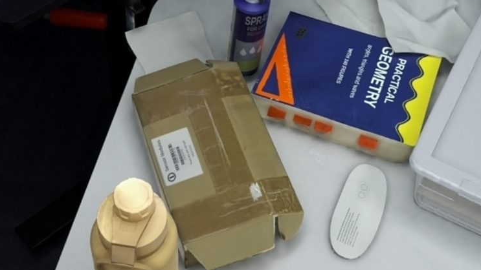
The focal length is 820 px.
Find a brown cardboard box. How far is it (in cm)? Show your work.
Pixel: (228, 208)
Opposite edges: (155, 180), (272, 141)
Size in the image = √((272 - 155)² + (180 - 141)²) = 123 px
Actual size ≈ 16.3 cm
Distance from the camera = focal length · actual size / size in the image = 820 · 16.3 / 123 = 108.7 cm
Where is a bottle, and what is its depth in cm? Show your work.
Pixel: (254, 21)
Opposite edges: (229, 28), (264, 34)
Size in the image = √((264 - 229)² + (34 - 28)²) = 36 px
Actual size ≈ 5.0 cm
Distance from the camera = focal length · actual size / size in the image = 820 · 5.0 / 36 = 113.9 cm
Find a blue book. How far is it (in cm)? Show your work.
Pixel: (329, 99)
Opposite edges: (266, 61), (425, 112)
Size in the image = √((425 - 266)² + (112 - 61)²) = 167 px
Actual size ≈ 23.8 cm
Distance from the camera = focal length · actual size / size in the image = 820 · 23.8 / 167 = 116.9 cm
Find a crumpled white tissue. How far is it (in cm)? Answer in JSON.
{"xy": [439, 22], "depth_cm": 129.1}
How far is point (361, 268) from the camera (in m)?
1.040
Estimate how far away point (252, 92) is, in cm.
115.5
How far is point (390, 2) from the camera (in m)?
1.279
